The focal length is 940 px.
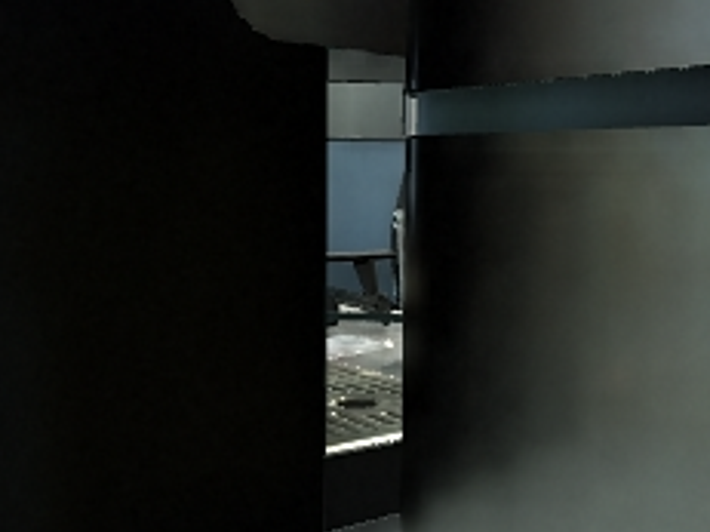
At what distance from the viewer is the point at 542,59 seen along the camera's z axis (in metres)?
0.209

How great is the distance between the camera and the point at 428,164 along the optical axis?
0.245 metres

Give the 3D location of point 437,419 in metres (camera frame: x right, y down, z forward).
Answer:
(0.022, 0.041, 0.246)

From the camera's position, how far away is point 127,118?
0.325 m

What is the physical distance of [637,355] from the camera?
0.189 meters

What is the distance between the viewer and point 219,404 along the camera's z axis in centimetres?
35.4

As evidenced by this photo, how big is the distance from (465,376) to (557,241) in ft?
0.154

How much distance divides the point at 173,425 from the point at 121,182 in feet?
0.288

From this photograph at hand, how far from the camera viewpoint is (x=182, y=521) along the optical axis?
1.143 ft

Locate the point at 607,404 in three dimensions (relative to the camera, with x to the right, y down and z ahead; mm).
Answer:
(54, 29, 196)

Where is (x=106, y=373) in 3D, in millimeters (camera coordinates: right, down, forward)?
(-84, 37, 327)

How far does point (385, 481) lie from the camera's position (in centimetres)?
40.8

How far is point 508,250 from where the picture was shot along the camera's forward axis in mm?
220

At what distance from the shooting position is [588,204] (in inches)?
7.83
